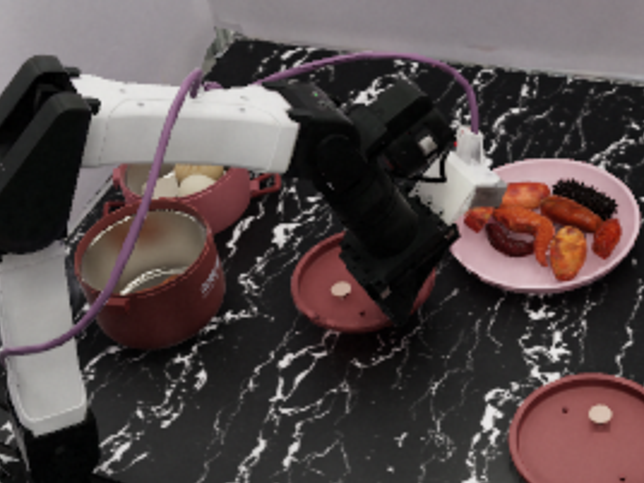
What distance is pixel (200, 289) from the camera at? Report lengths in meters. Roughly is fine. 1.3 m
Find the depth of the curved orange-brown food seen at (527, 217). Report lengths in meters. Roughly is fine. 1.3 m
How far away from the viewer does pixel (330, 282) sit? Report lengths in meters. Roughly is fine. 1.3 m
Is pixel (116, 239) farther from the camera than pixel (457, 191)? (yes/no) yes
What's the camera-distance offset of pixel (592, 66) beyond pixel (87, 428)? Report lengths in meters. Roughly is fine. 0.5 m
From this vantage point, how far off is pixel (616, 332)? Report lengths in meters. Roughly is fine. 1.2 m
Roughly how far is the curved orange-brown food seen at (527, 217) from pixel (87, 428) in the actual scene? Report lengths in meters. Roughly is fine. 0.5 m
